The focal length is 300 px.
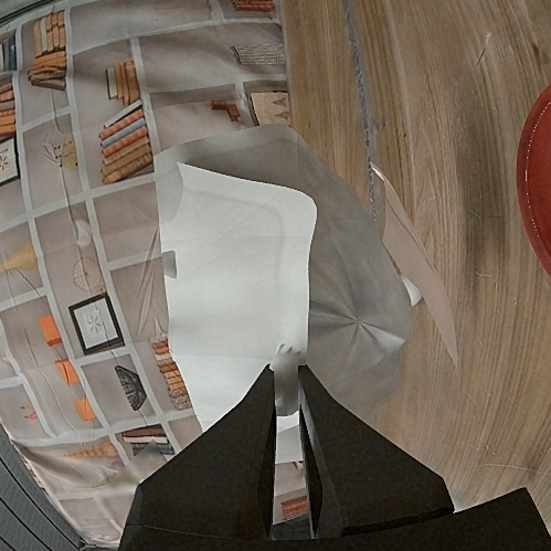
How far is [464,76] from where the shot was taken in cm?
20.3

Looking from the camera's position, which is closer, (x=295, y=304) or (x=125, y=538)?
(x=125, y=538)

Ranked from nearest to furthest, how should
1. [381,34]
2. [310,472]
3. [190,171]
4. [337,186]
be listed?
[310,472], [190,171], [337,186], [381,34]

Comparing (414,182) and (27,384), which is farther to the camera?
(27,384)

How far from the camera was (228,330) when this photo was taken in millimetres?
109

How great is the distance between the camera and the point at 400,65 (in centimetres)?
27.6

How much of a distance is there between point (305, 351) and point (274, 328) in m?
0.014

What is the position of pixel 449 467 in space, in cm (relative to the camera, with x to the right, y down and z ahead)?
(23.2, 25.5, 28.7)

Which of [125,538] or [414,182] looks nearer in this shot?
[125,538]

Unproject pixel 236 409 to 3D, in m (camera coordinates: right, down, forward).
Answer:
(-0.010, 0.034, 0.070)

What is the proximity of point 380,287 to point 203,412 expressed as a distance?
0.116 metres

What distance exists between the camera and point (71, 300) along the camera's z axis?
0.510 meters

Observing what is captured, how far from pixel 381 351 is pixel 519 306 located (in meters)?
0.160

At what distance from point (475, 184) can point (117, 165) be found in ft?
1.952

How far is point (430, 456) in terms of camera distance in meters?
0.326

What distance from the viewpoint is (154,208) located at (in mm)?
549

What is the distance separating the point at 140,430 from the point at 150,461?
0.329ft

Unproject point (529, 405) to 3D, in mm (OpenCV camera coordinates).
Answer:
(242, 121, 188)

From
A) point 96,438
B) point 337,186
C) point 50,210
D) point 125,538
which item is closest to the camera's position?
point 125,538

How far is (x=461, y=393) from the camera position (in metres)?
0.277

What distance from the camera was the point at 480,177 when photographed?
0.223m

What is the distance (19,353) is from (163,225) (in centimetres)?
65.0

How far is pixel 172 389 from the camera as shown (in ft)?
1.961
